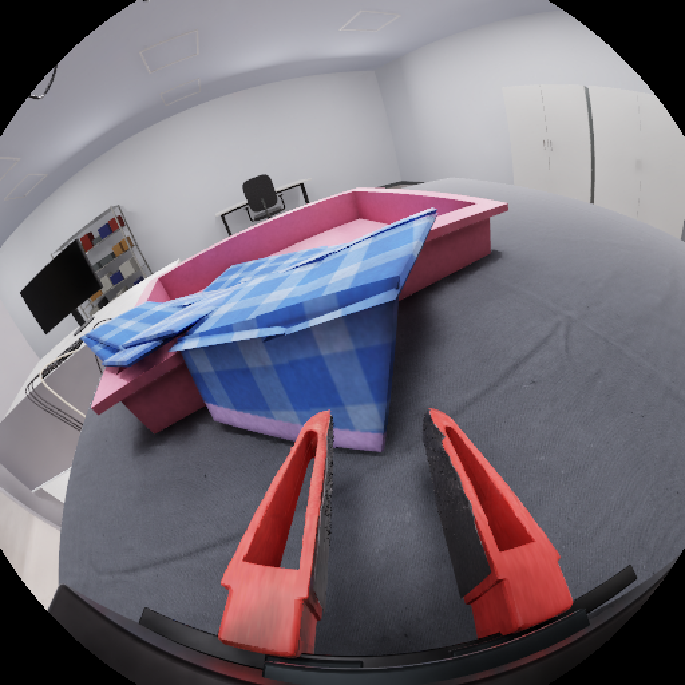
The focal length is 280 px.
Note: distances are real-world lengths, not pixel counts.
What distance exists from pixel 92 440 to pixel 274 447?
0.216 meters

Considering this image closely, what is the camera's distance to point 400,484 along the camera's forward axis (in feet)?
0.363

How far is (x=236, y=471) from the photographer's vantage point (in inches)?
5.31

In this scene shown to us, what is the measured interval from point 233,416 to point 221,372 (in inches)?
1.25

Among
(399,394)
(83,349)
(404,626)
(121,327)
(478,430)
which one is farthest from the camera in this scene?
(83,349)

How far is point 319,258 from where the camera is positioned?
0.168m

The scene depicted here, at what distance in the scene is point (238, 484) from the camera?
0.128 meters

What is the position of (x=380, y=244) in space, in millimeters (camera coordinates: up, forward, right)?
(50, 132, 19)

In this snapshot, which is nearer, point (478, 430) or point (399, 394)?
point (478, 430)

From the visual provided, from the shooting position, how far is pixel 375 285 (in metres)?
0.088

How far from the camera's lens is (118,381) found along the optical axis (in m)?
0.136

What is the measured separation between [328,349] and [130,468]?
18.4cm

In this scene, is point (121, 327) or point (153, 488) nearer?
point (153, 488)

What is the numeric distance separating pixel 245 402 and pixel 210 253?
1.015 ft

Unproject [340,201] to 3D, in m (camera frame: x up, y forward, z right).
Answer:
(0.231, 0.410, -0.003)

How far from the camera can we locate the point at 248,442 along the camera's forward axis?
0.150 meters

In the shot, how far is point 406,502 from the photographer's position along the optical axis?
0.339 feet
